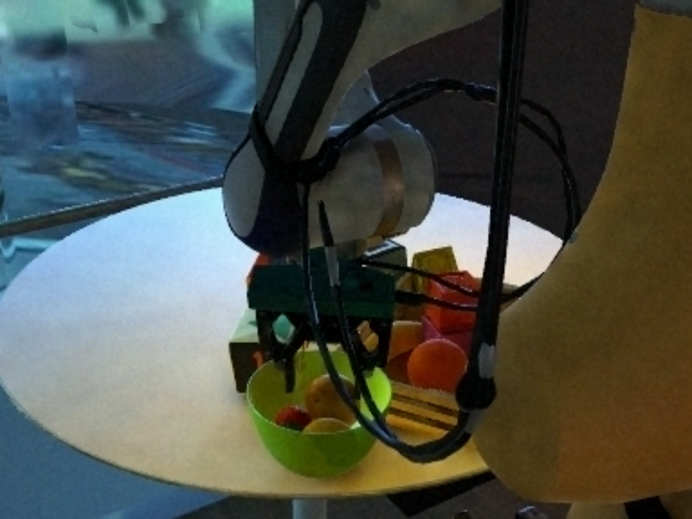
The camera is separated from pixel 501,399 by 0.406 meters.
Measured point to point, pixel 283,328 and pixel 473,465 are 0.264 meters apart.
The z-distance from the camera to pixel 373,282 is 0.758 meters.
